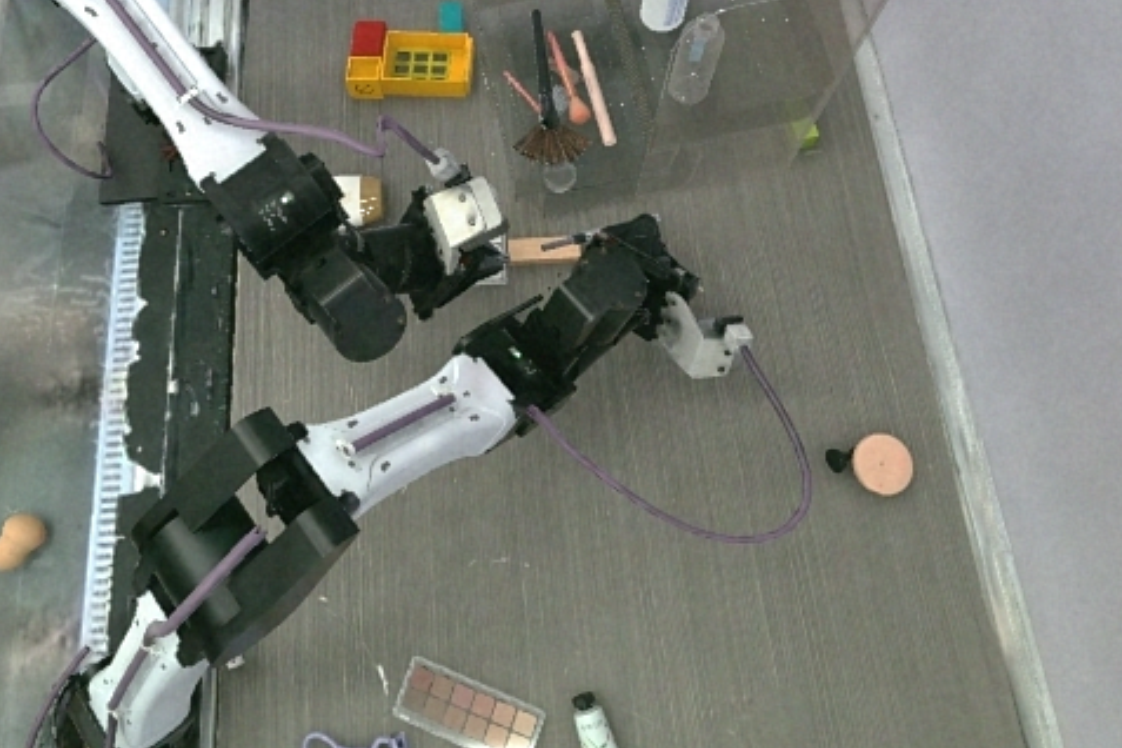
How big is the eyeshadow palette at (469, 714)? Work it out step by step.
True span ~ 12.5 cm
Opposite edges: (402, 685), (535, 743)
Apparent span = sqrt((535 - 402)**2 + (743 - 685)**2) = 145 px
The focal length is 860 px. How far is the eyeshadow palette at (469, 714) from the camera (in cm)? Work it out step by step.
Depth = focal length * true span / apparent span = 860 * 12.5 / 145 = 74.1 cm
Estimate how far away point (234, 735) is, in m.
0.774
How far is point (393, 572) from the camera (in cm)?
81.2
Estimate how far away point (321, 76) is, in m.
1.008
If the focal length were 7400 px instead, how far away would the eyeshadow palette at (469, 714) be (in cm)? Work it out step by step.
Depth = focal length * true span / apparent span = 7400 * 12.5 / 145 = 637.9 cm
